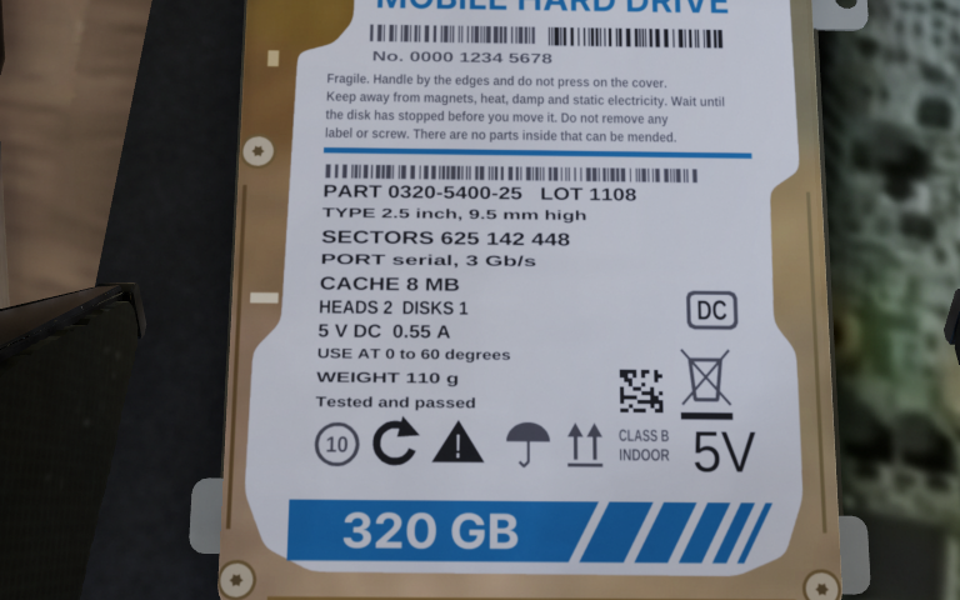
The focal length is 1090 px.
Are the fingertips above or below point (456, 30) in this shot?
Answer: below
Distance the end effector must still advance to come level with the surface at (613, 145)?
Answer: 2.9 centimeters
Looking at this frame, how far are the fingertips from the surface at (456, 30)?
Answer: 4.2 centimeters
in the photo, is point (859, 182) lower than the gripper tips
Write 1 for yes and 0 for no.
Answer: 0
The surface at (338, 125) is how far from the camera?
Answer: 13.1 centimeters
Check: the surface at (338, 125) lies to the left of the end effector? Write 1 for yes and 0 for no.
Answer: 1
